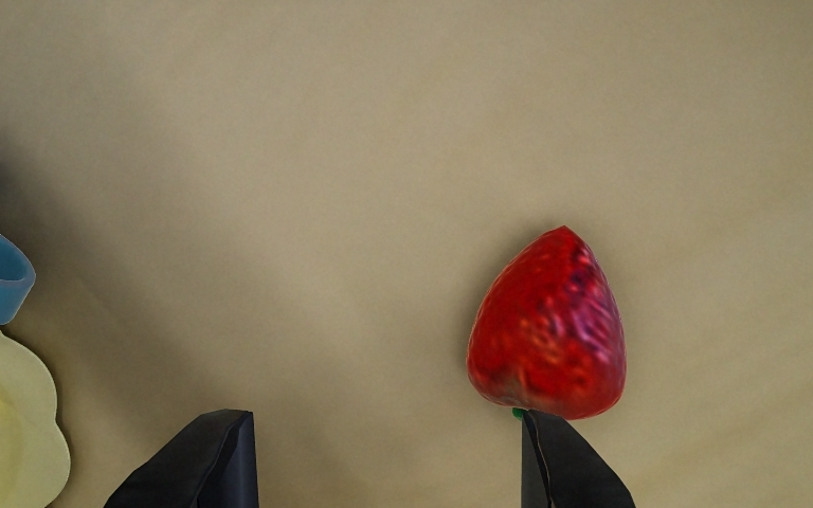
* **claw tip to the red strawberry at 577,372 distance:** 5 cm
* **sideways move to the surface at 573,333:** right 4 cm
* **TCP vertical move in camera frame for the surface at 573,333:** up
* **fingertip-to-surface at 783,113 lateral offset:** right 10 cm
* **offset to the surface at 33,162, gripper frame:** left 9 cm, up 5 cm, forward 6 cm
* **camera depth of the surface at 783,113:** 22 cm
* **Cam-frame end effector up/down to face the surface at 783,113:** up
